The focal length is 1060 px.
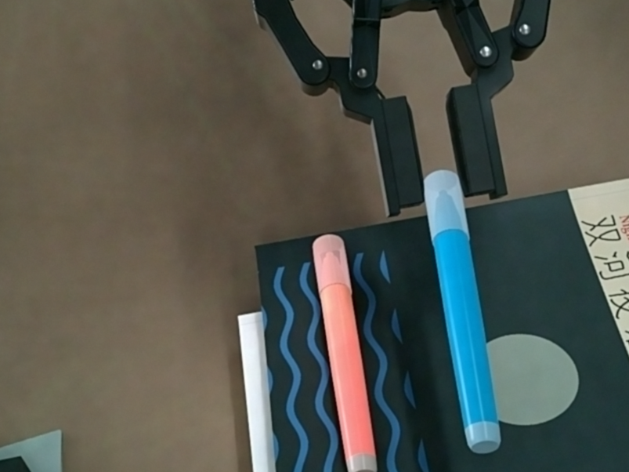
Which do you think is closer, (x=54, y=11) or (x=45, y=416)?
(x=45, y=416)

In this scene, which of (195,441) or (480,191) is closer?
(480,191)

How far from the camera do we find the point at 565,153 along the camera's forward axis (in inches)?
24.60

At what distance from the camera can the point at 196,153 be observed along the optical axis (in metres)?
0.670

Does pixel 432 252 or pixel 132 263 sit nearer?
pixel 432 252

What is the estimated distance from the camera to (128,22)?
0.781m

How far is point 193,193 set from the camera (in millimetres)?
645

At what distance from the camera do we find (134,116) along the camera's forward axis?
70.4 centimetres

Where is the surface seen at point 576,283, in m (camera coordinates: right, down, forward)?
(0.122, 0.022, 0.496)

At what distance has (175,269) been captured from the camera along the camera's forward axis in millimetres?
603

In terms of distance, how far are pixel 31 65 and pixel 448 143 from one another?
1.035ft

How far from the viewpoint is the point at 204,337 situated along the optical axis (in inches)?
22.28

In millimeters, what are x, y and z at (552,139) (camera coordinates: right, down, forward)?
(143, -58, 635)

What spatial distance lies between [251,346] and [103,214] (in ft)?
0.573

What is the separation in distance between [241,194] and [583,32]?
25.5 centimetres

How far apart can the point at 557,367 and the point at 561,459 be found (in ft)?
0.154

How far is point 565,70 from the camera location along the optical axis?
0.676 metres
